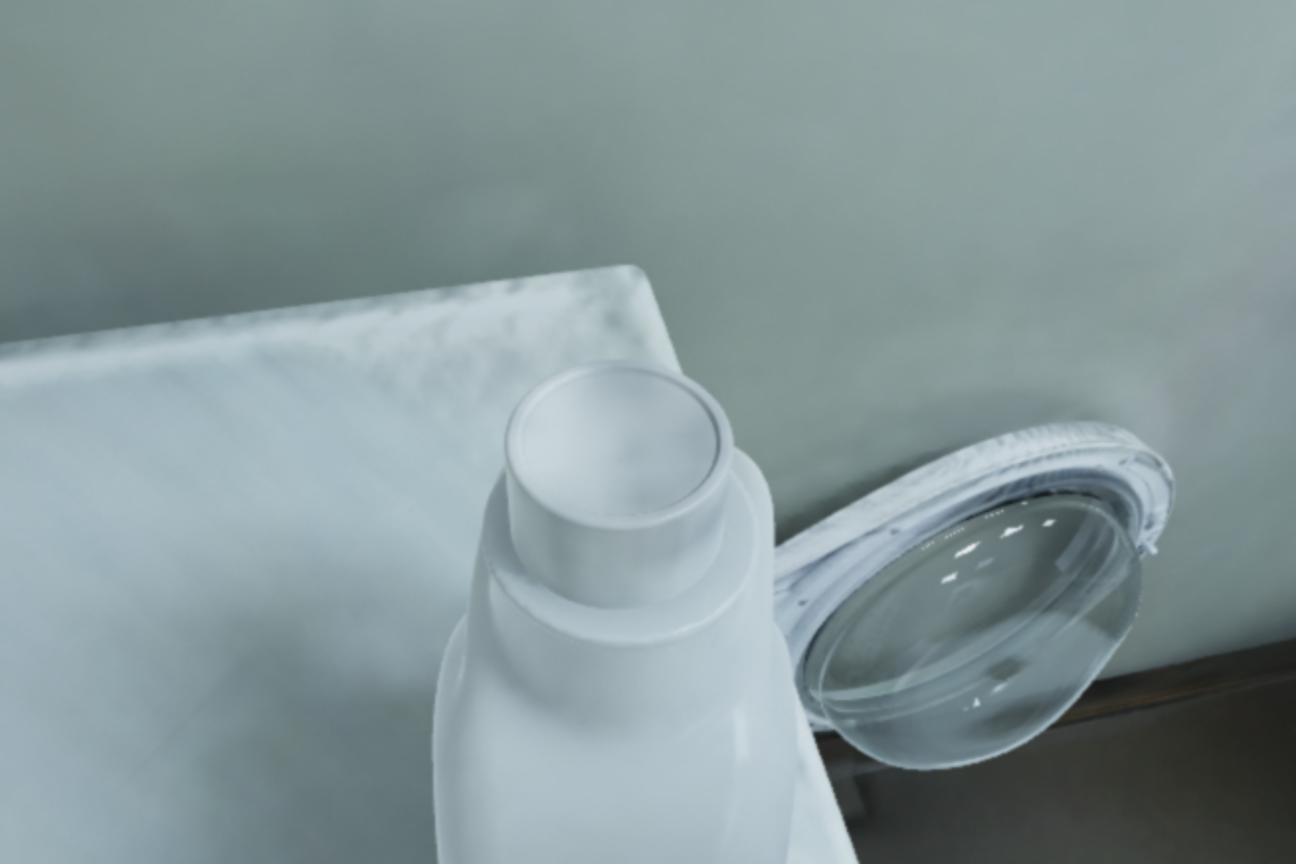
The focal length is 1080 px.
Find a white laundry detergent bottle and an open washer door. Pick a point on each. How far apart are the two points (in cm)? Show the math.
White laundry detergent bottle: pixel (665, 787), depth: about 24.4 cm
Open washer door: pixel (1023, 576), depth: about 104.1 cm
Gap in the image plane: about 43.0 cm
Depth gap = 104.1 - 24.4 = 79.7 cm
Distance = sqrt(gap in the image plane^2 + depth gap^2) = sqrt(43.0^2 + 79.7^2) = 90.6 cm
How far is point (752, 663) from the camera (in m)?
0.249
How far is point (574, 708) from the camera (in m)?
0.241
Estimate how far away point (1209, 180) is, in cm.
94.1
